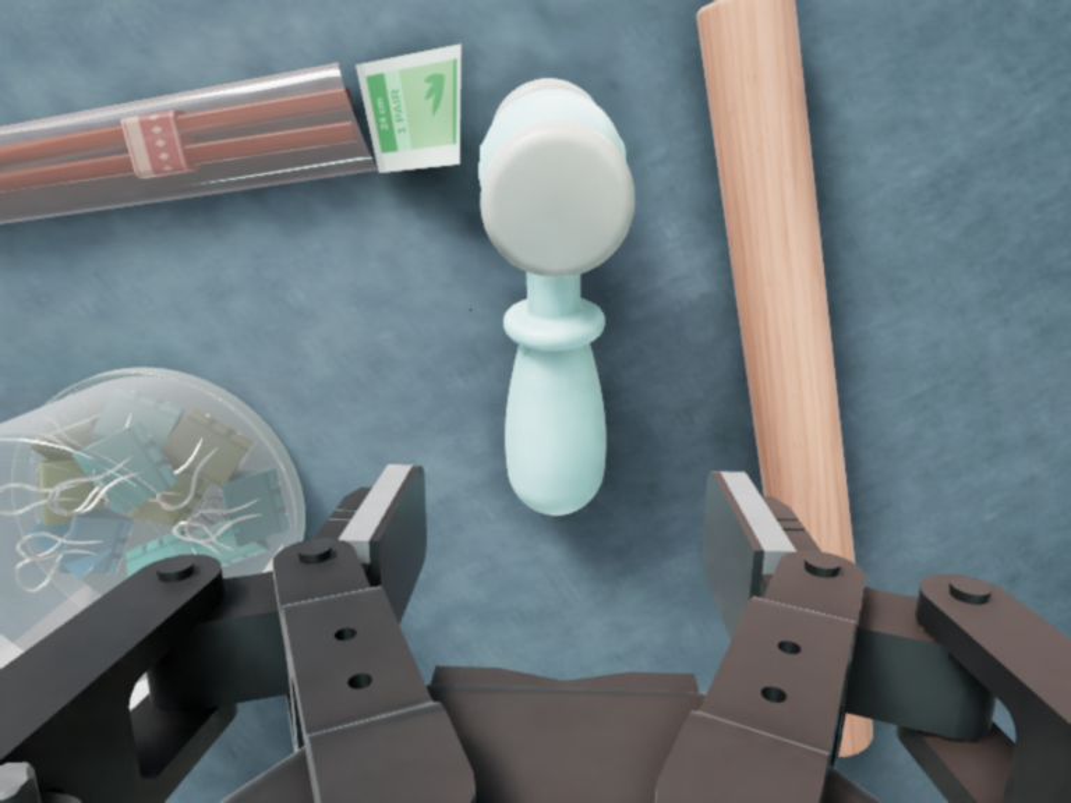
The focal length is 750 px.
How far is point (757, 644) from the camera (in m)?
0.083
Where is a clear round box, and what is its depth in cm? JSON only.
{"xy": [201, 385], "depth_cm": 24.6}
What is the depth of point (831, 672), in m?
0.079
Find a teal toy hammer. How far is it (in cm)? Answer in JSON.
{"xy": [543, 135], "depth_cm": 15.5}
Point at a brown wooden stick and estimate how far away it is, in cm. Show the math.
Pixel: (771, 276)
Edges: (735, 287), (824, 277)
Size in the image = sqrt((824 - 735)^2 + (287 - 277)^2) = 90 px
Physical size: about 2.5 cm
Depth = focal length * physical size / size in the image = 750 * 2.5 / 90 = 20.8 cm
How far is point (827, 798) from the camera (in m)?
0.070
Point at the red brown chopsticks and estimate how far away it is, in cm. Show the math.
Pixel: (124, 172)
Edges: (224, 85), (238, 190)
Size in the image = sqrt((238 - 224)^2 + (190 - 85)^2) = 106 px
Physical size: about 3.0 cm
Depth = focal length * physical size / size in the image = 750 * 3.0 / 106 = 21.2 cm
